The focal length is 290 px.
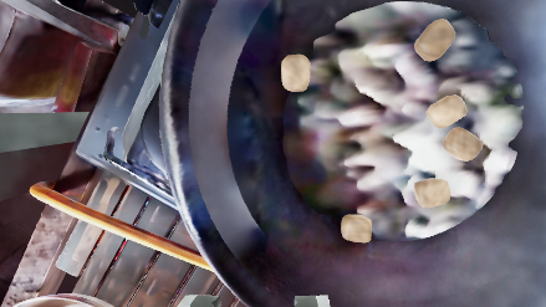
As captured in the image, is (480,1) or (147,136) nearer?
(480,1)

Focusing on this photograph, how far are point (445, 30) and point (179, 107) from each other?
154 millimetres

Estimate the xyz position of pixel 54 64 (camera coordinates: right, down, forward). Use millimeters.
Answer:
(-674, -273, 994)

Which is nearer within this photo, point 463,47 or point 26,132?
point 463,47

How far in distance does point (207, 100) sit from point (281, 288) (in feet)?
0.40

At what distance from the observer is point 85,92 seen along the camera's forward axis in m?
1.09

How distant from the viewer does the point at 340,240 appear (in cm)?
20.3

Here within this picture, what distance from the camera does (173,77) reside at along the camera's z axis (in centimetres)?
15.4

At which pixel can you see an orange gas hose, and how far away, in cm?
(166, 246), 34.1 cm

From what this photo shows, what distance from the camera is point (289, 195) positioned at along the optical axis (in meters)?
0.20

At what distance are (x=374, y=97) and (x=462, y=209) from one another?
101mm

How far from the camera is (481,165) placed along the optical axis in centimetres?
19.1

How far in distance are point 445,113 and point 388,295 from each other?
0.408ft

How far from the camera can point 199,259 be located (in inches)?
13.59

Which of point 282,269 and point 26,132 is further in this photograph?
point 26,132

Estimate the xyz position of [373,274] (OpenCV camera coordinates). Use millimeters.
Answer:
(72, 85, 194)

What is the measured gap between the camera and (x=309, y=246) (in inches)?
7.82

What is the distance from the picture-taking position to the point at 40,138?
75.9 centimetres
